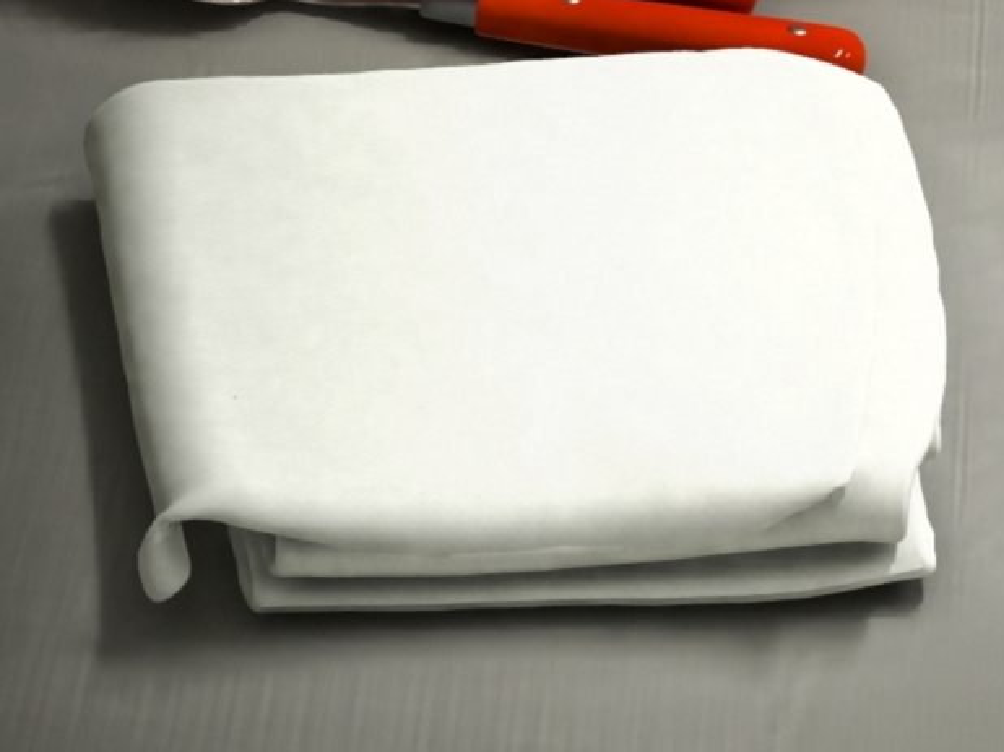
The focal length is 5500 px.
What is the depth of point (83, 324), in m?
1.129
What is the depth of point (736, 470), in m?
1.059
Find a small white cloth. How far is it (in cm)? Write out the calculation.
Position in the image: (332, 369)
Opposite edges: (122, 359), (943, 313)
Size in the image = √((943 - 122)² + (359 - 313)²) = 822 px
Real size ≈ 16.4 cm
Depth = focal length · real size / size in the image = 5500 · 16.4 / 822 = 109.7 cm
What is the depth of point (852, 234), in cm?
112.1
